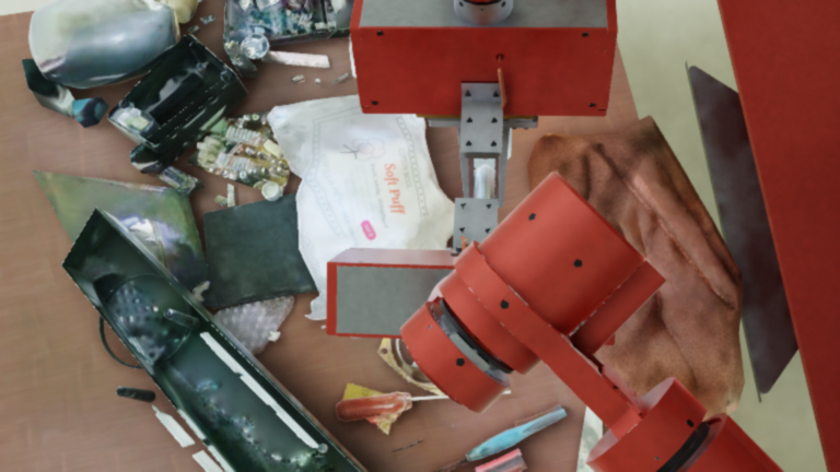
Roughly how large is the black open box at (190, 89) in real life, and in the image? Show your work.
Actual size ≈ 10.6 cm
Opposite edges: (137, 143), (220, 60)
Size in the image = sqrt((220 - 137)^2 + (143 - 60)^2) = 117 px
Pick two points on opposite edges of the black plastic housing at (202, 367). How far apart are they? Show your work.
Actual size ≈ 7.4 cm
Opposite edges: (169, 401), (234, 336)
Size in the image = sqrt((234 - 169)^2 + (401 - 336)^2) = 92 px
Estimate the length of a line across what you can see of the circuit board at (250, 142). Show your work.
Actual size ≈ 7.2 cm
Opposite edges: (234, 180), (264, 111)
Size in the image = sqrt((264 - 234)^2 + (180 - 111)^2) = 75 px
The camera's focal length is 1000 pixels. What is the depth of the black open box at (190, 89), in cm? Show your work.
Depth = focal length * actual size / size in the image = 1000 * 10.6 / 117 = 90.6 cm
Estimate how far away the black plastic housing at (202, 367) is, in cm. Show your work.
Depth = focal length * actual size / size in the image = 1000 * 7.4 / 92 = 80.4 cm
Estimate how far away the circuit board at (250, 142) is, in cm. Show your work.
Depth = focal length * actual size / size in the image = 1000 * 7.2 / 75 = 96.0 cm
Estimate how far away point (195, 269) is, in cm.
88.8
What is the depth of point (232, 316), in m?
0.878
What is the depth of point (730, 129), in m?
0.915
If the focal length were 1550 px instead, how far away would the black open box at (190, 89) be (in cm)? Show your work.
Depth = focal length * actual size / size in the image = 1550 * 10.6 / 117 = 140.4 cm
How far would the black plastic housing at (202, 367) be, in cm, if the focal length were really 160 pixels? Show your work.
Depth = focal length * actual size / size in the image = 160 * 7.4 / 92 = 12.9 cm
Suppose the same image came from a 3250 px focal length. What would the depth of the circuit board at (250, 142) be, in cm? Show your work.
Depth = focal length * actual size / size in the image = 3250 * 7.2 / 75 = 312.0 cm
